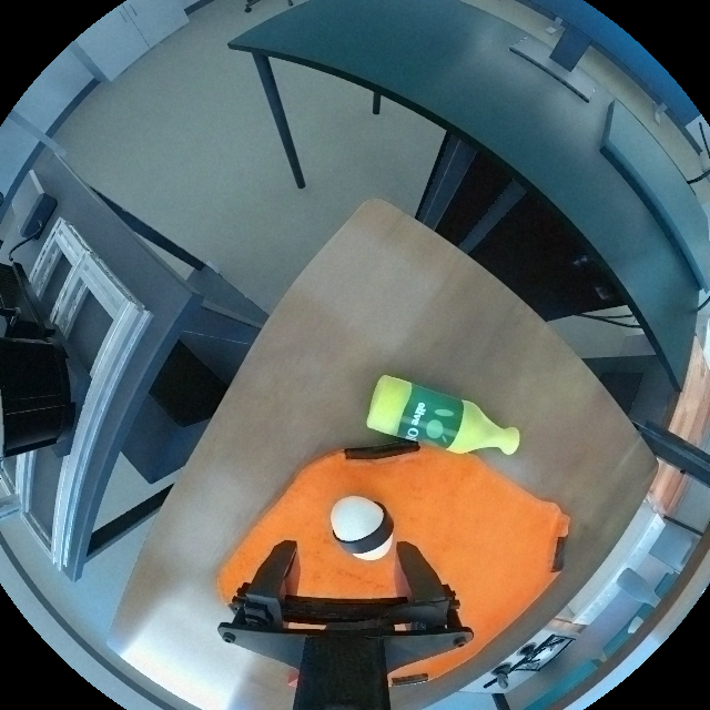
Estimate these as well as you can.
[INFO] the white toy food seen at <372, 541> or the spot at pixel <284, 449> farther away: spot at pixel <284, 449>
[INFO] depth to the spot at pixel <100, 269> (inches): 6.5
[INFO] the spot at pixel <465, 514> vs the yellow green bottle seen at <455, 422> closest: yellow green bottle seen at <455, 422>
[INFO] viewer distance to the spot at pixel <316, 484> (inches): 7.4
